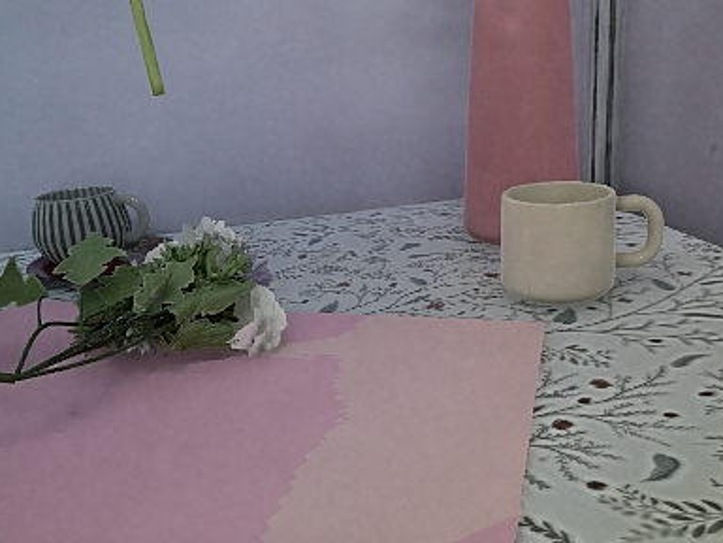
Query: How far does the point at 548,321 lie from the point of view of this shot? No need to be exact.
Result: From the viewpoint of this photo, the point at 548,321 is 54 cm away.
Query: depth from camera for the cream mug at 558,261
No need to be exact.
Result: Measured from the camera, the cream mug at 558,261 is 55 cm away.
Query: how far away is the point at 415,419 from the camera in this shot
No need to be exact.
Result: The depth of the point at 415,419 is 40 cm.
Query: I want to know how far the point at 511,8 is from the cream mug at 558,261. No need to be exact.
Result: The distance separating the point at 511,8 and the cream mug at 558,261 is roughly 27 cm.
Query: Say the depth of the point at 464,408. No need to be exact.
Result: Looking through the camera, the point at 464,408 is about 41 cm away.
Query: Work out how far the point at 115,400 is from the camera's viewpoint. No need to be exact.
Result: The point at 115,400 is at a depth of 46 cm.
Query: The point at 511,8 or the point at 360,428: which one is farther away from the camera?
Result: Of the point at 511,8 and the point at 360,428, the one farther from the camera is the point at 511,8.
